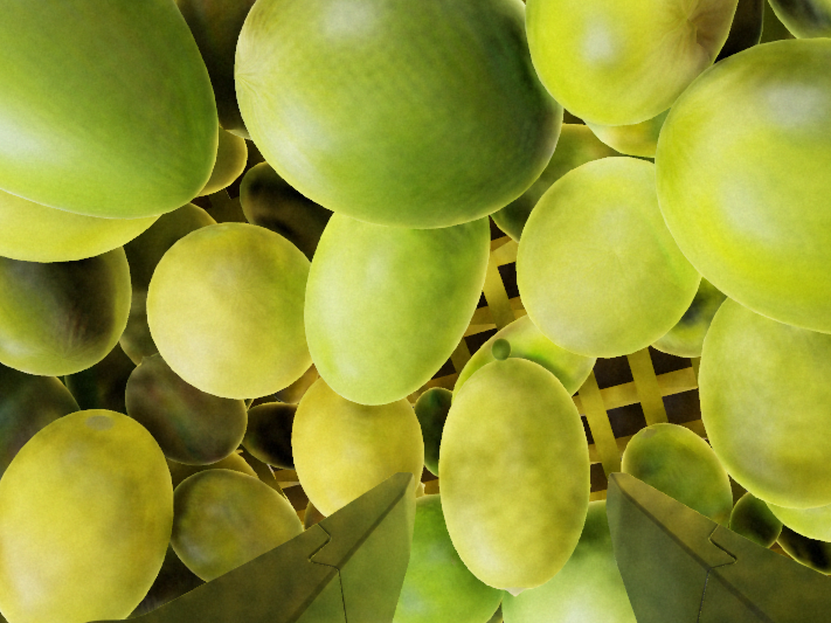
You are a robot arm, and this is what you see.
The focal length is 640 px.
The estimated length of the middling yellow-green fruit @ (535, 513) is 56 mm.
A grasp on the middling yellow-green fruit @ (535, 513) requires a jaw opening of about 35 mm.
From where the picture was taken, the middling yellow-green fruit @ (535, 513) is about 140 mm away.
